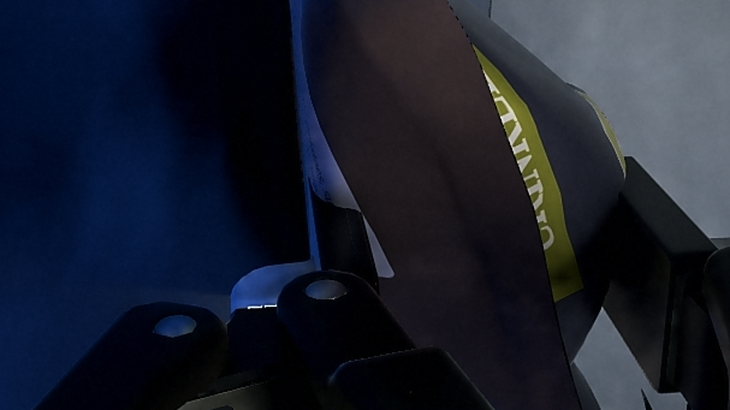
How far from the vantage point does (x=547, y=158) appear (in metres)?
0.141

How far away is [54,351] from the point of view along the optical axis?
0.521 ft

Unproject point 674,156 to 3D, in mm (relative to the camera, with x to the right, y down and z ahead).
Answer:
(112, -17, 390)

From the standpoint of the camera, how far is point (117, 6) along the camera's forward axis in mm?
165

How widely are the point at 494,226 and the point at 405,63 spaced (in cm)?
2.9

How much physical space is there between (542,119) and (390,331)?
0.130 feet

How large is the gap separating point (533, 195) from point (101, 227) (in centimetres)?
7.0

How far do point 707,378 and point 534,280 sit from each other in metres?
0.024

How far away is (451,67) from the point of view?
0.401 feet

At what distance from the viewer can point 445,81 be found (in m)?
0.124

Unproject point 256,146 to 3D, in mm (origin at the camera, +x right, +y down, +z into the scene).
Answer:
(-23, -13, 221)

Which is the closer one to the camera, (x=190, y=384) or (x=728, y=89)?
(x=190, y=384)

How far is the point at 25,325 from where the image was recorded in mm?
151

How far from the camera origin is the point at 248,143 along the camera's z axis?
21.6cm

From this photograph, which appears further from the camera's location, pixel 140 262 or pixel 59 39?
pixel 140 262

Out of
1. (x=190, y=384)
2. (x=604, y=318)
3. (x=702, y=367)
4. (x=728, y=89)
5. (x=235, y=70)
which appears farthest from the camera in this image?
(x=604, y=318)

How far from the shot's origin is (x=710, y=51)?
0.381 meters

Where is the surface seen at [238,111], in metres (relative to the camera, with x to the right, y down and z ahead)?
(-0.026, -0.019, 0.211)

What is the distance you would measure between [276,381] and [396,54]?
0.040m

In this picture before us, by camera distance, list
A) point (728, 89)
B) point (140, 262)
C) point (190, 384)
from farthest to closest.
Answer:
point (728, 89) → point (140, 262) → point (190, 384)

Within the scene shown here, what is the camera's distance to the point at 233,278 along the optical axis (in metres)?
0.217

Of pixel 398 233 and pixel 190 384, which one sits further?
pixel 398 233

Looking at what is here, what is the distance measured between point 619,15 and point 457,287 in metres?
0.261
